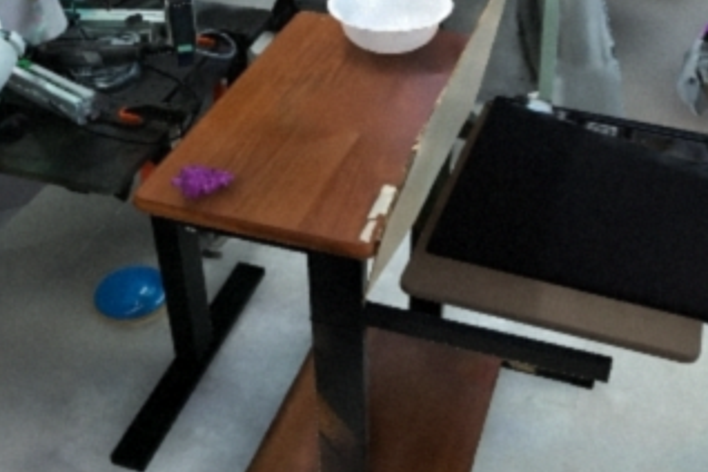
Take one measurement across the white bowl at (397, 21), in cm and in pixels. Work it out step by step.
Physical size ≈ 19.3 cm
Edges: (331, 15), (449, 15)
Size in pixels = 449 - 331 = 118 px
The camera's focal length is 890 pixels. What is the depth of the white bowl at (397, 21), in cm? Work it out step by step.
Distance = focal length · physical size / size in pixels = 890 · 19.3 / 118 = 145.6 cm
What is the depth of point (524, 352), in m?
1.15
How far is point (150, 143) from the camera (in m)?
1.35
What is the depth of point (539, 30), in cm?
214.9
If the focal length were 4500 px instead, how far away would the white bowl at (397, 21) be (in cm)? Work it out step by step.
Distance = focal length · physical size / size in pixels = 4500 · 19.3 / 118 = 736.0 cm
